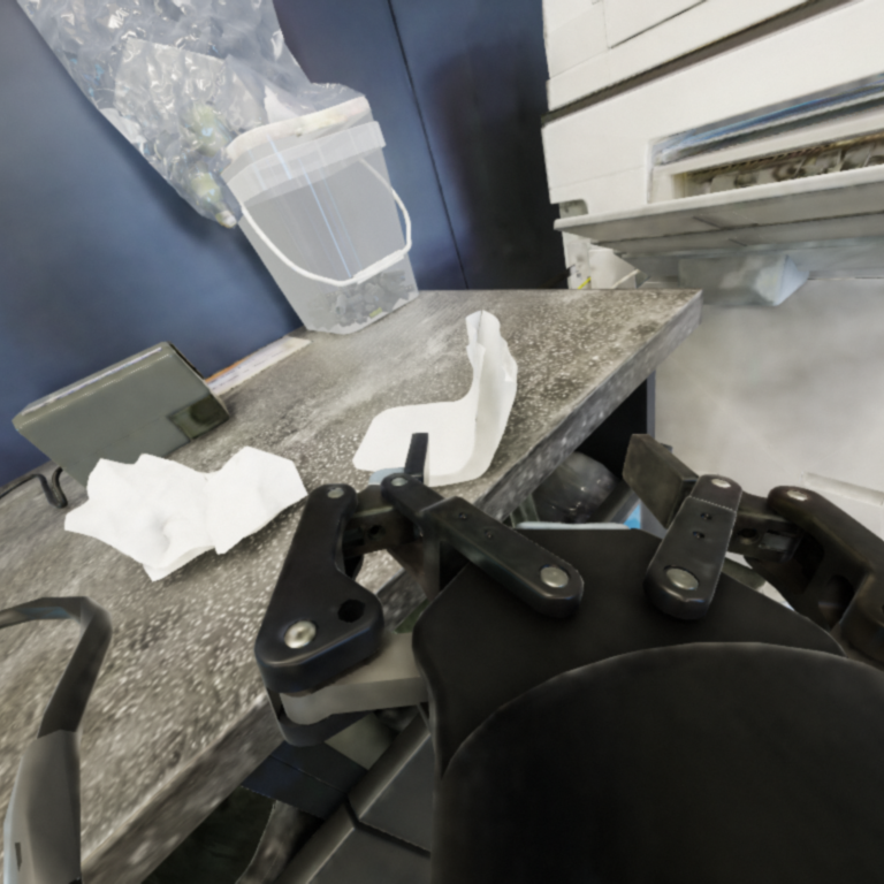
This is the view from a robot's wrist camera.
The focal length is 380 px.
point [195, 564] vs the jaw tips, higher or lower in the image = Lower
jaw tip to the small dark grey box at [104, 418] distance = 43.9cm
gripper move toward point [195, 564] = Left by 20.8cm / down by 11.3cm / forward by 3.5cm
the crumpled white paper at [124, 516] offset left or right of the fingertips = Left by 24.0cm
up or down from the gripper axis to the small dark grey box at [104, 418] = Down
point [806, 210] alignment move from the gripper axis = Right by 25.5cm / up by 11.0cm
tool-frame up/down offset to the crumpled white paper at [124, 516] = Down by 7.2cm
